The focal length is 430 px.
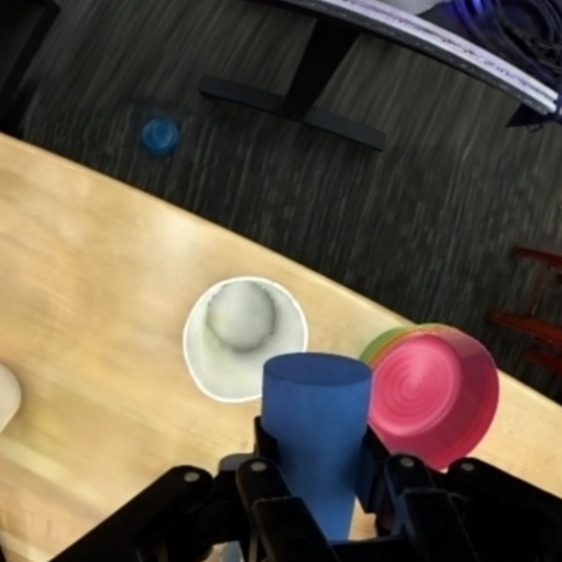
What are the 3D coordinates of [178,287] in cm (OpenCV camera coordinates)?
(-8.2, 0.5, 34.2)

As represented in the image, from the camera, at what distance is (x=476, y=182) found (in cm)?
139.8

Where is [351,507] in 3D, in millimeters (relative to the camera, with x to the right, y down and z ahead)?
(28, 82, 142)

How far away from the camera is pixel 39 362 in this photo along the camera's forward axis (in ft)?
1.10

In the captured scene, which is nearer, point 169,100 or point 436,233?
point 169,100

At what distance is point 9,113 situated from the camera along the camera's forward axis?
1218 millimetres

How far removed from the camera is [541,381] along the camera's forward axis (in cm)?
151.7

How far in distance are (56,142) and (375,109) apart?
1.05m

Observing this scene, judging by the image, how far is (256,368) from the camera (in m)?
0.31

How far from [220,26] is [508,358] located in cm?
155.6

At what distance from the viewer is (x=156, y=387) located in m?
0.35

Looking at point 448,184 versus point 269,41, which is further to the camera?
point 448,184

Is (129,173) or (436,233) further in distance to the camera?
(436,233)

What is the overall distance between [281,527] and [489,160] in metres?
1.59

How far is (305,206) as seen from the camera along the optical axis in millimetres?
1354

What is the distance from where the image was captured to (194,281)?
0.34 m

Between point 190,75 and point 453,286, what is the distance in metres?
1.12

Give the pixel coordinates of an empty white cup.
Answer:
[260,328]
